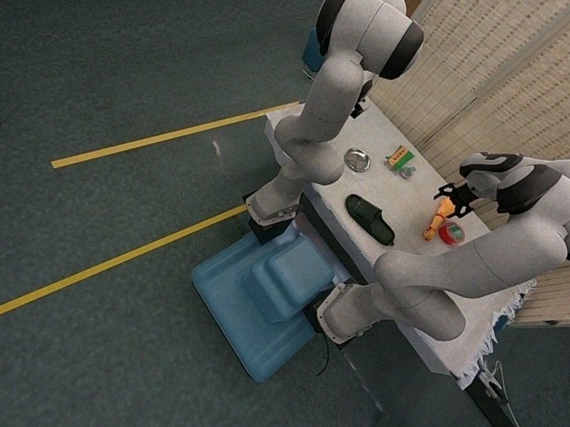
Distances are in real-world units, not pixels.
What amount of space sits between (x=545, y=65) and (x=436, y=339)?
3.847ft

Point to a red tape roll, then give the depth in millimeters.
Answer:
[458, 230], 1217 millimeters

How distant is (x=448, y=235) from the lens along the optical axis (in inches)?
46.28

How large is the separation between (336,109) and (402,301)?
49.3 cm

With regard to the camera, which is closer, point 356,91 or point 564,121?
point 356,91

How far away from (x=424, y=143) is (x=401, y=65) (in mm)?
1178

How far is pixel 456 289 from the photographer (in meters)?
0.554

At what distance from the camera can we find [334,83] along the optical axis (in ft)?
1.659

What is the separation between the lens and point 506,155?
71.8 cm

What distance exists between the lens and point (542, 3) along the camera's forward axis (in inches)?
37.10

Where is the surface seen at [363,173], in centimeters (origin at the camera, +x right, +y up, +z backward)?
(40.2, 19.8, -126.2)

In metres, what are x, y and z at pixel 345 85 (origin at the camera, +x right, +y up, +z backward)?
(0.125, 0.255, -0.504)

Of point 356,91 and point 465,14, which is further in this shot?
point 465,14

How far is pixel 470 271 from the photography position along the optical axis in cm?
52.9

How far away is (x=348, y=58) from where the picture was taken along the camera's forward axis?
50.6cm

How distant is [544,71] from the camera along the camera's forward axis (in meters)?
1.033

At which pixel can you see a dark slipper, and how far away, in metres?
[378, 231], 1.119 metres

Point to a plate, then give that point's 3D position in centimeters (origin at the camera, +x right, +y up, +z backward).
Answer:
(357,161), at (37.5, 26.6, -128.3)

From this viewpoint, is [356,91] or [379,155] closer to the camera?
[356,91]

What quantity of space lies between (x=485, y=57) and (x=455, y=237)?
2.629 feet
